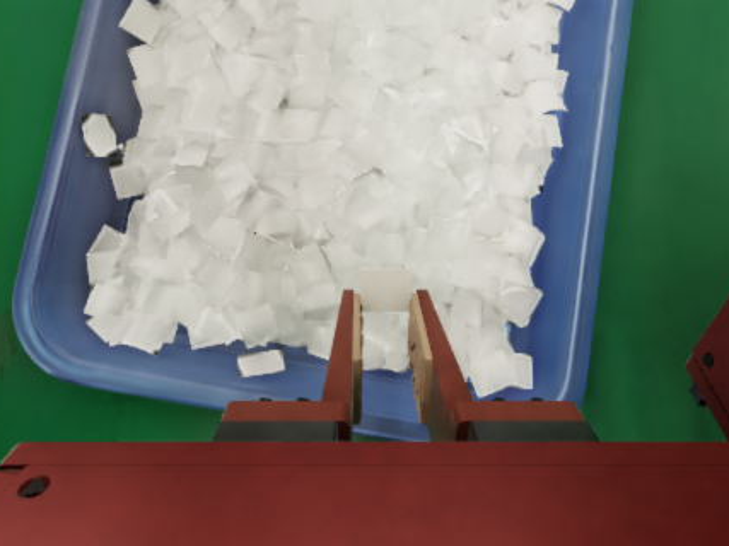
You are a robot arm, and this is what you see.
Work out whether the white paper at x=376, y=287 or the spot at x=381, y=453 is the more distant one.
Looking at the white paper at x=376, y=287 and the spot at x=381, y=453, the one further back is the white paper at x=376, y=287.
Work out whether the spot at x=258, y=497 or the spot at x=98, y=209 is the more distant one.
Looking at the spot at x=258, y=497 and the spot at x=98, y=209, the one further back is the spot at x=98, y=209.
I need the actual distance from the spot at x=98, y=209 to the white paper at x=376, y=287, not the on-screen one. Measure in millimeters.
The estimated distance from the white paper at x=376, y=287 to the spot at x=98, y=209 is 158 mm.
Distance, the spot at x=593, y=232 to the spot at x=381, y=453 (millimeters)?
A straight line from the spot at x=593, y=232 to the spot at x=381, y=453 would be 174 mm long.
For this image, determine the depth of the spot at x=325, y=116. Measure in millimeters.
The depth of the spot at x=325, y=116 is 251 mm.
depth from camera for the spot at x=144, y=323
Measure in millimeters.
The range from the camera to the spot at x=144, y=323 is 232 mm.
